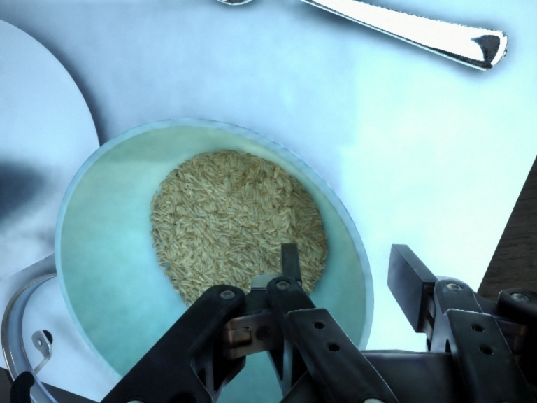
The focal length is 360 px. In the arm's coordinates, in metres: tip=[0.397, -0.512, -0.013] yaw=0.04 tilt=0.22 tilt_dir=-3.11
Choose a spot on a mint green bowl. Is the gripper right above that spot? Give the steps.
Mint green bowl: pixel (94, 292)
Spot straight below the gripper: (342, 251)
Gap right in the image ≈ -0.128 m
Gap up in the image ≈ -0.028 m
Image right, in the arm's axes = (cos(yaw), sin(yaw)) = (cos(0.04), sin(0.04)) = (0.999, 0.040)
Image up, in the arm's axes = (-sin(yaw), cos(yaw)) = (-0.040, 0.999)
Move = gap right * image right + gap up * image up = -0.128 * (0.999, 0.040) + (-0.028) * (-0.040, 0.999) = (-0.127, -0.033) m
Target = tip + move = (0.397, -0.512) + (-0.127, -0.033) = (0.270, -0.545) m
Distance to move = sqrt((-0.127)^2 + (-0.033)^2) = 0.131 m
Lined up (within 0.02 m)? 0.131 >= 0.02, so no
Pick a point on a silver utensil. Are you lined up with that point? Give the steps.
Silver utensil: pixel (482, 52)
Spot straight below the gripper: (342, 251)
Gap right in the image ≈ 0.058 m
Gap up in the image ≈ 0.094 m
Image right, in the arm's axes = (cos(yaw), sin(yaw)) = (cos(0.04), sin(0.04)) = (0.999, 0.040)
Image up, in the arm's axes = (-sin(yaw), cos(yaw)) = (-0.040, 0.999)
Move = gap right * image right + gap up * image up = 0.058 * (0.999, 0.040) + 0.094 * (-0.040, 0.999) = (0.054, 0.096) m
Target = tip + move = (0.397, -0.512) + (0.054, 0.096) = (0.451, -0.416) m
Distance to move = sqrt(0.054^2 + 0.096^2) = 0.110 m
Lined up (within 0.02 m)? 0.110 >= 0.02, so no
